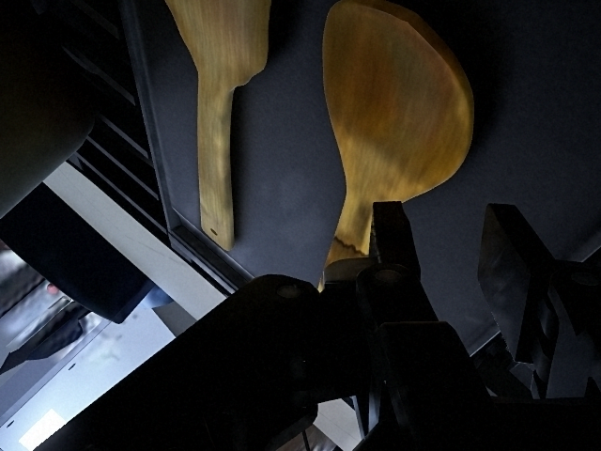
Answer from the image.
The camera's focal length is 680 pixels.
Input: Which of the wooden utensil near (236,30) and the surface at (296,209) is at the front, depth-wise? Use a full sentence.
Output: In the comparison between the wooden utensil near (236,30) and the surface at (296,209), the closer to the camera is the wooden utensil near (236,30).
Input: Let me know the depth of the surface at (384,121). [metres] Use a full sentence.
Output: Along the camera's viewing axis, the surface at (384,121) is 0.239 m out.
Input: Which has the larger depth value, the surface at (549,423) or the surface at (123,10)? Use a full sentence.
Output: Of the surface at (549,423) and the surface at (123,10), the one farther from the camera is the surface at (123,10).
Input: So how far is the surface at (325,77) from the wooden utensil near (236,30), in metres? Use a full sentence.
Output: The surface at (325,77) and the wooden utensil near (236,30) are 0.042 m apart.
